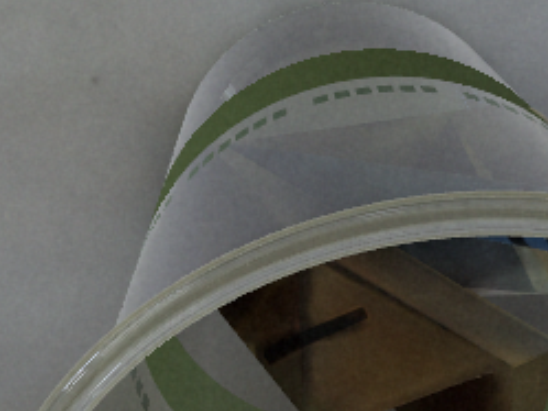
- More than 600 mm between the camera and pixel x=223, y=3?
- Nope.
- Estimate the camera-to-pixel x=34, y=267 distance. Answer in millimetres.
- 271 mm.
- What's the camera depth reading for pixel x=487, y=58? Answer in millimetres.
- 259 mm.
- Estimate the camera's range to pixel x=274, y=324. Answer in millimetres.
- 219 mm.
